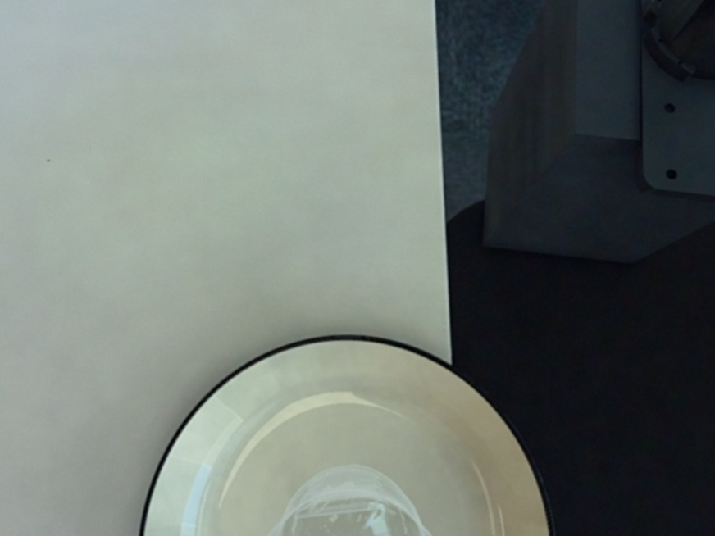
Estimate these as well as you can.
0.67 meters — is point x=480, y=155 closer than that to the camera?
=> nope
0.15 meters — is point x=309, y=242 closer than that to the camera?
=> nope
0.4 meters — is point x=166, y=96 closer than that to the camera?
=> yep
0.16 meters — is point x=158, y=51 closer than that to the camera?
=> nope
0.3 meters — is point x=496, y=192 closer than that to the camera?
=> nope
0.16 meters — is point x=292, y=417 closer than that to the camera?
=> nope
